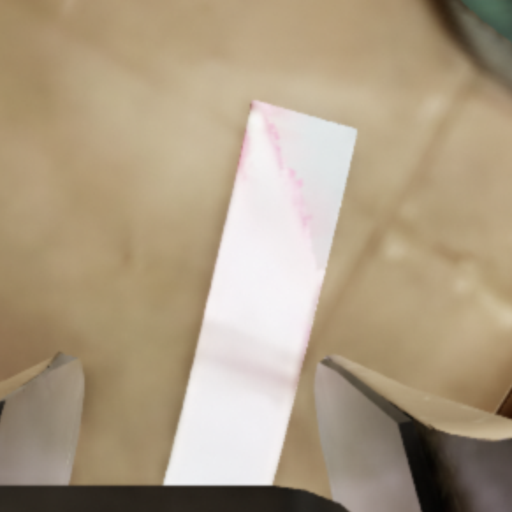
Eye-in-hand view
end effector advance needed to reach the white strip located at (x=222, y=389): 0.022 metres.
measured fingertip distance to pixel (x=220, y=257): 0.051 metres.
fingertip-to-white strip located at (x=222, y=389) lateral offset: Right 0.008 metres.
